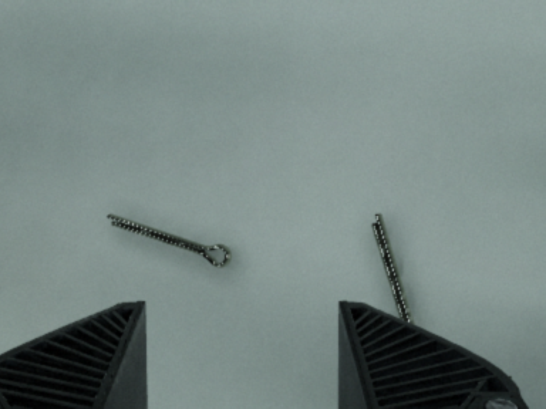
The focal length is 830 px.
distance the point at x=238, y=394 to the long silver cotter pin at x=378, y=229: 7.9 cm
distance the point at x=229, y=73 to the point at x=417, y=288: 10.1 cm
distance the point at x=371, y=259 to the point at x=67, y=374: 15.7 cm
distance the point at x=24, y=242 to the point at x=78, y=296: 3.3 cm
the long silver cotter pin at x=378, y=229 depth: 27.3 cm
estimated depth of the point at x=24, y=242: 33.0 cm
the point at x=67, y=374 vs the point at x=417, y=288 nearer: the point at x=67, y=374
